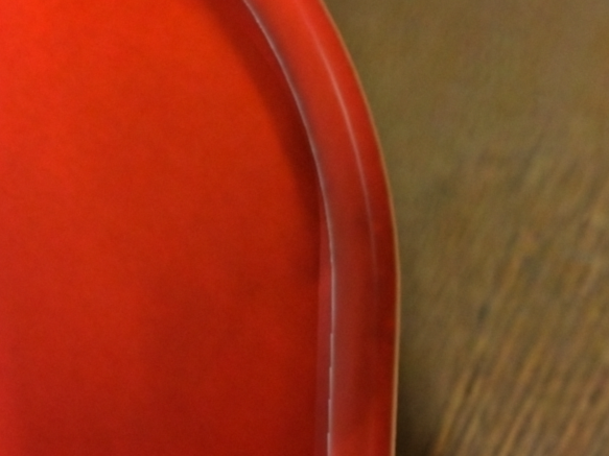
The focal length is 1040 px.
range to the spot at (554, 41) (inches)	5.8
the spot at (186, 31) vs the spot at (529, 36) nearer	spot at (186, 31)
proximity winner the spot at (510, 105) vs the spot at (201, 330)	spot at (201, 330)
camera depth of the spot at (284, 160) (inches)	4.6
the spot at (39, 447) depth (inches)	5.9
